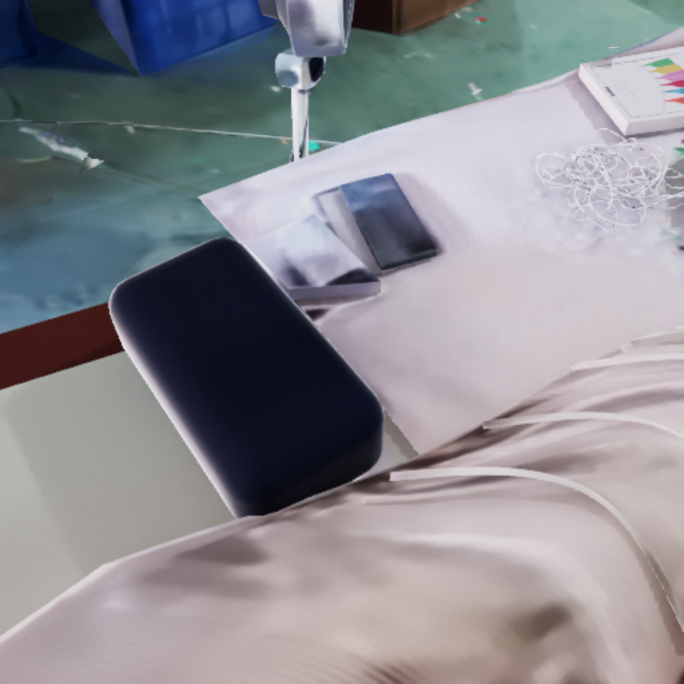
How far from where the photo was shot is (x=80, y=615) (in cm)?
55.8

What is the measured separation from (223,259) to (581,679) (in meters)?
0.48

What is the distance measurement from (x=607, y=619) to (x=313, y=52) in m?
1.35

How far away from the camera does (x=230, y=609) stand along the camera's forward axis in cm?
55.0

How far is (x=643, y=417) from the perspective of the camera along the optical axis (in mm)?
642

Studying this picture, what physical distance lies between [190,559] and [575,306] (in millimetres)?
494

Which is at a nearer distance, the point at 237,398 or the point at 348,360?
the point at 237,398

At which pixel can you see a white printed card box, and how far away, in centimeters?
(637,80), 107.2 centimeters

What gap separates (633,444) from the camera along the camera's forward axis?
622 mm

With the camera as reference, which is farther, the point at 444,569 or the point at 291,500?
the point at 291,500

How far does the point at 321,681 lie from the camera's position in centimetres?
50.2

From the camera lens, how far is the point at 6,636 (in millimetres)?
549

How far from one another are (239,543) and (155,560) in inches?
2.59

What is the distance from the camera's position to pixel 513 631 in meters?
0.52

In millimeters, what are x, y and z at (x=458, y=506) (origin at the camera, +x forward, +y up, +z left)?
(610, -132, -93)

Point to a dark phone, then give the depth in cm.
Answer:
[381,233], 90.7 cm

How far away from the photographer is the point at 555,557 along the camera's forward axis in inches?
21.95

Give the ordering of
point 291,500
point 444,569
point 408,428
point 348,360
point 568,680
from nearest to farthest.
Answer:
point 568,680, point 444,569, point 291,500, point 408,428, point 348,360

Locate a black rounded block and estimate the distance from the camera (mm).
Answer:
[194,311], 714 mm

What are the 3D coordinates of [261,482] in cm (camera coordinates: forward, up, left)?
(61.0, -11.2, 6.5)
